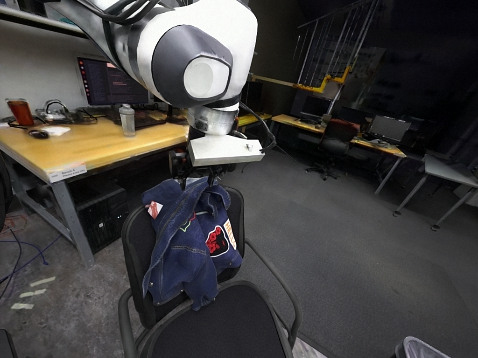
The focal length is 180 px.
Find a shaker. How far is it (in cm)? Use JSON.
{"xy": [125, 116], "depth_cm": 134.7}
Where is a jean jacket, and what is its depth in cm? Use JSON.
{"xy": [192, 262], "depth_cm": 55.1}
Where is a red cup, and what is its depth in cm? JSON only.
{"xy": [24, 117], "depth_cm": 121.3}
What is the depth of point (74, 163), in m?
0.98
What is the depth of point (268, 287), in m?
1.36
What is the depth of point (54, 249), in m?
1.30
